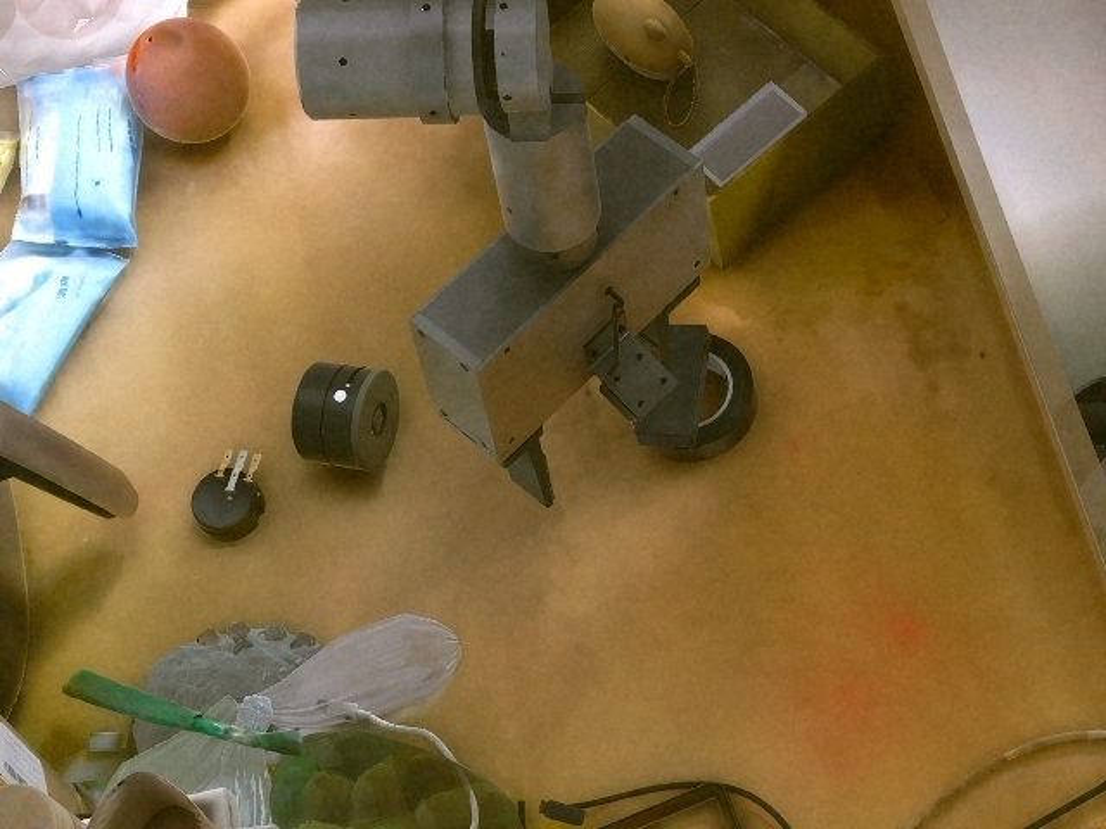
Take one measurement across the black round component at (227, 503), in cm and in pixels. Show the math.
True size ≈ 4.6 cm
Edges: (222, 457), (232, 540)
Size in pixels = √((232 − 222)² + (540 − 457)²) = 84 px
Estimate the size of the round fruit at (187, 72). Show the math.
True size ≈ 7.3 cm
Edges: (187, 17), (187, 143)
Size in pixels = 143 − 17 = 126 px
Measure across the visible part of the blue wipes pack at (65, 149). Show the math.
True size ≈ 7.1 cm
Edges: (20, 148), (141, 151)
Size in pixels = √((141 − 20)² + (151 − 148)²) = 121 px
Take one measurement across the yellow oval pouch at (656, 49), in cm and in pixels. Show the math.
True size ≈ 3.9 cm
Edges: (632, 68), (687, 27)
Size in pixels = √((687 − 632)² + (68 − 27)²) = 69 px
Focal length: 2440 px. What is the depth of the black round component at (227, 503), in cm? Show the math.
Depth = focal length × true size / size in pixels = 2440 × 4.6 / 84 = 133.6 cm
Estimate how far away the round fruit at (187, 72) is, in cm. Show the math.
Depth = focal length × true size / size in pixels = 2440 × 7.3 / 126 = 141.4 cm
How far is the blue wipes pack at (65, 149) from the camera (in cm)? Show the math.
Depth = focal length × true size / size in pixels = 2440 × 7.1 / 121 = 143.2 cm
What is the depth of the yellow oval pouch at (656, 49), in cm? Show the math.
Depth = focal length × true size / size in pixels = 2440 × 3.9 / 69 = 137.9 cm
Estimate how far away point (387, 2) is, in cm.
96.6
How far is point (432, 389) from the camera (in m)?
1.127
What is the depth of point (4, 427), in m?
1.231
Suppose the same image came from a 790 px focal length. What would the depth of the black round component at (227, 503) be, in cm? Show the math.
Depth = focal length × true size / size in pixels = 790 × 4.6 / 84 = 43.3 cm
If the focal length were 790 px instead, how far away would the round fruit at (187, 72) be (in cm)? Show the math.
Depth = focal length × true size / size in pixels = 790 × 7.3 / 126 = 45.8 cm
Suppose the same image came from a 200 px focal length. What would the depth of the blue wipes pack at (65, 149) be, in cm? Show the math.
Depth = focal length × true size / size in pixels = 200 × 7.1 / 121 = 11.7 cm
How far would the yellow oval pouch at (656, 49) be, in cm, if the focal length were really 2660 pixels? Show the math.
Depth = focal length × true size / size in pixels = 2660 × 3.9 / 69 = 150.3 cm
